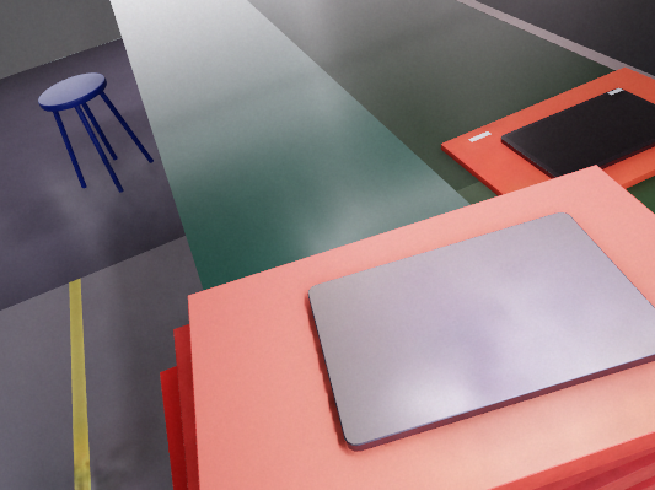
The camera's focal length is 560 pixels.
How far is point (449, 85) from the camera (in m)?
1.19
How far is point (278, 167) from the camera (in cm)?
107.7
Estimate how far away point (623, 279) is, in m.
0.45
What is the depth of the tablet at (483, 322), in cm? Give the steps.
Actual span ≈ 25.2 cm
Opposite edges: (327, 371), (628, 278)
Span in pixels = √((628 - 327)² + (371 - 278)²) = 315 px
Depth = focal length · actual span / span in pixels = 560 · 25.2 / 315 = 44.8 cm
